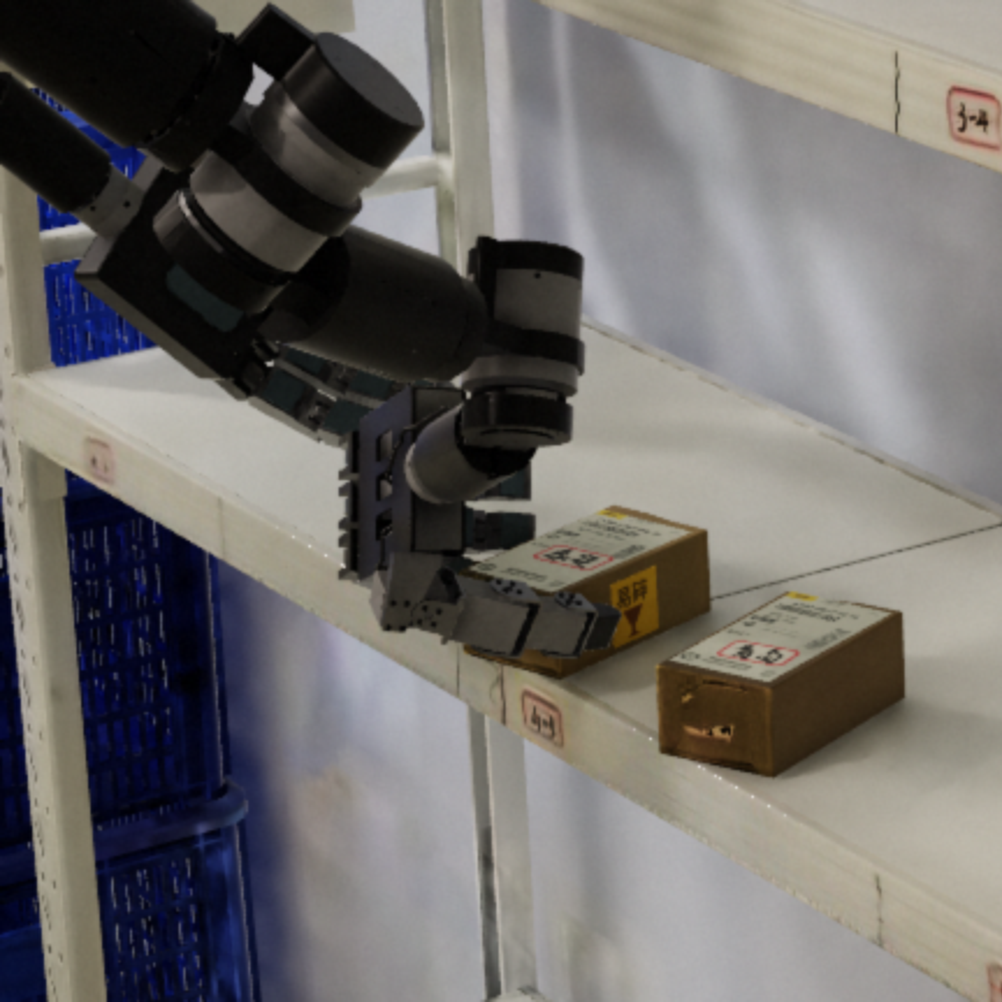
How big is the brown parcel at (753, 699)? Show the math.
Actual span ≈ 17.0 cm
Edges: (661, 751), (902, 615)
Span in pixels = sqrt((902 - 661)^2 + (751 - 615)^2) = 277 px
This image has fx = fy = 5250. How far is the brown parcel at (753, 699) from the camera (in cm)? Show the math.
Depth = focal length * actual span / span in pixels = 5250 * 17.0 / 277 = 322.2 cm
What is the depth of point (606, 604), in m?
3.226
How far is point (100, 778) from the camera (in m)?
4.547
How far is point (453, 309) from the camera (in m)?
2.837
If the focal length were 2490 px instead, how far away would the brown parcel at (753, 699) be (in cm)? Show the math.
Depth = focal length * actual span / span in pixels = 2490 * 17.0 / 277 = 152.8 cm
